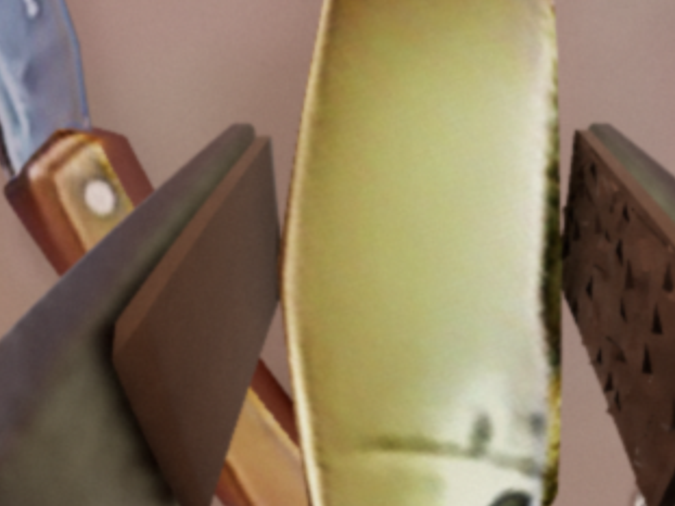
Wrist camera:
How much distance separates the camera from the kitchen knife near (29,7)? Use inches. -> 4.8 inches
how far away is the point at (396,183) from the camera in this shot
Use inches. -> 3.1 inches
Is distance camera to the point at (608,279) smaller than 1.3 inches? (Y/N) -> N
Which of these is closer to the viewer: the point at (467,155) or the point at (105,196)? -> the point at (467,155)
